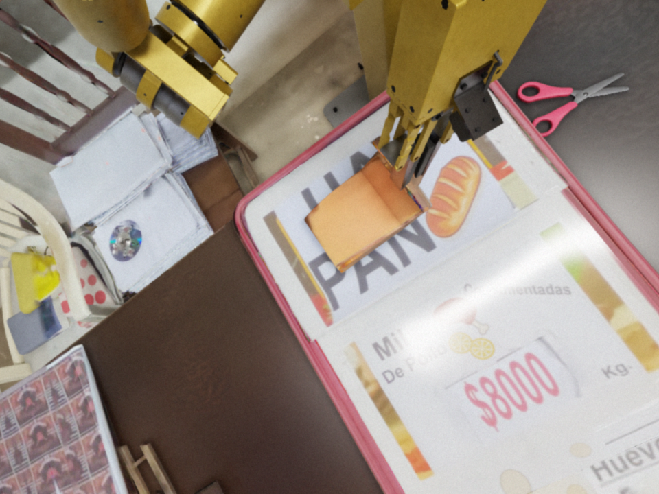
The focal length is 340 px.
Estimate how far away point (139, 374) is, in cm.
63.9
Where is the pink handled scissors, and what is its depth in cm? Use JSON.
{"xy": [551, 91], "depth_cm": 48.0}
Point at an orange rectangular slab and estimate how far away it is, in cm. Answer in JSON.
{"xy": [362, 228], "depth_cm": 50.6}
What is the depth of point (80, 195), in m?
0.94
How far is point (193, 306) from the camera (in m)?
0.62
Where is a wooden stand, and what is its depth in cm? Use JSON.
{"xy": [171, 490], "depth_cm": 59.4}
